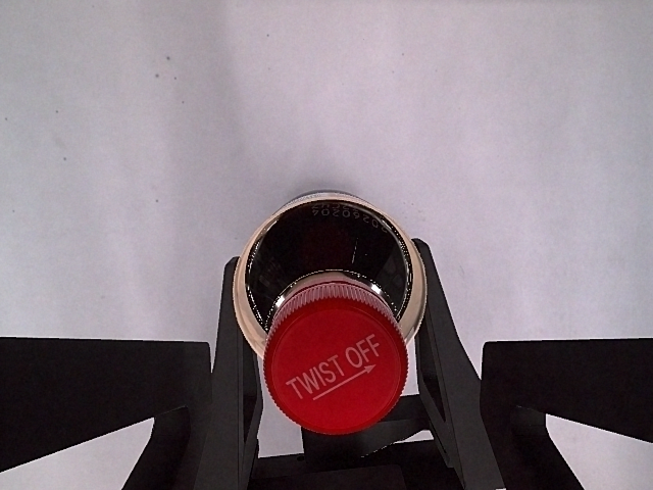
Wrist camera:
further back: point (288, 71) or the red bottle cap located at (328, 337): point (288, 71)
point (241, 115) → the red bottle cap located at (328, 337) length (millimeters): 177
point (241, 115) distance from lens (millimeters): 243
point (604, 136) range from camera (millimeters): 247
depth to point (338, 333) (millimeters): 94
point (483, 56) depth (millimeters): 240
